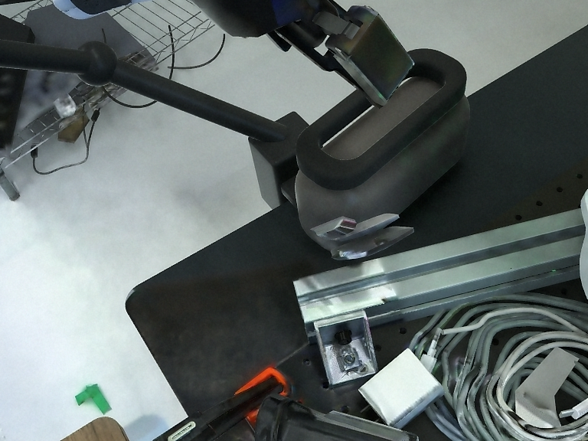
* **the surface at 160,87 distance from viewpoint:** 0.59 m
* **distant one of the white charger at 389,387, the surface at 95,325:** the surface at 95,325
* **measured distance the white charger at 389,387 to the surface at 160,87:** 0.32 m
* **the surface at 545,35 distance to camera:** 1.83 m
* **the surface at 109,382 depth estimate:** 1.38 m
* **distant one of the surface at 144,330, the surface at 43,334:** the surface at 43,334
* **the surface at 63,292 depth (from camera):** 1.52 m
